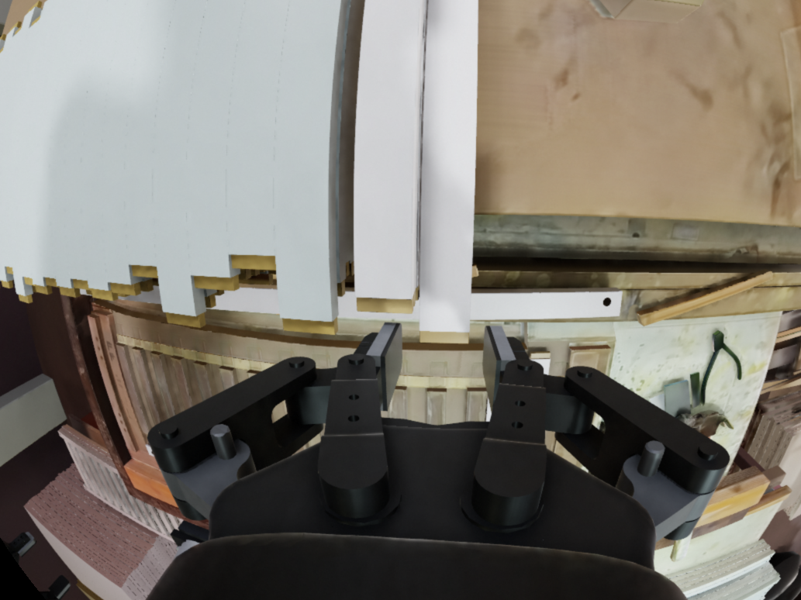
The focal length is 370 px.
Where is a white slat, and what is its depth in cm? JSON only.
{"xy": [448, 8], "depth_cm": 13.8}
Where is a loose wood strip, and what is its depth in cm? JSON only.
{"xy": [668, 312], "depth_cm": 30.8}
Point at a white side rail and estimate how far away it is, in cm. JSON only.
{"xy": [495, 303], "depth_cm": 29.3}
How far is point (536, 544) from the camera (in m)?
0.044
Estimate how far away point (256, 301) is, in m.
0.295
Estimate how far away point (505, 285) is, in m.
0.317
